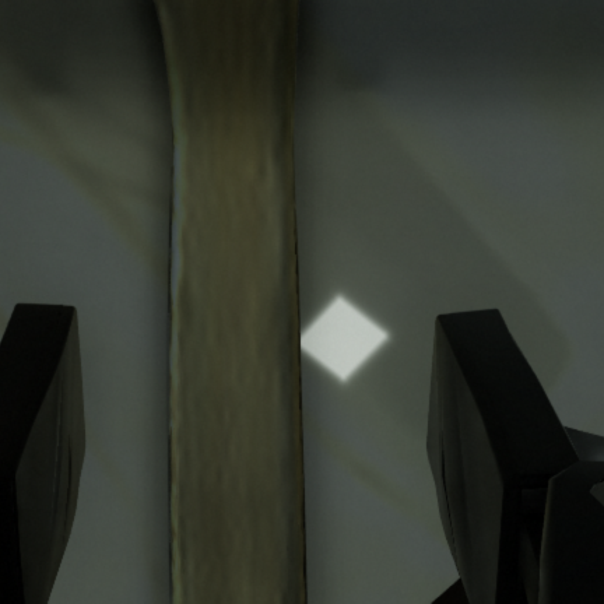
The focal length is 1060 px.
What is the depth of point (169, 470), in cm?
20.5
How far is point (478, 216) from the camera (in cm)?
18.5
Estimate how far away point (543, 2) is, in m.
0.170
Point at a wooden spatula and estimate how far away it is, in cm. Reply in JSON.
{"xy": [250, 515], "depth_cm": 20.1}
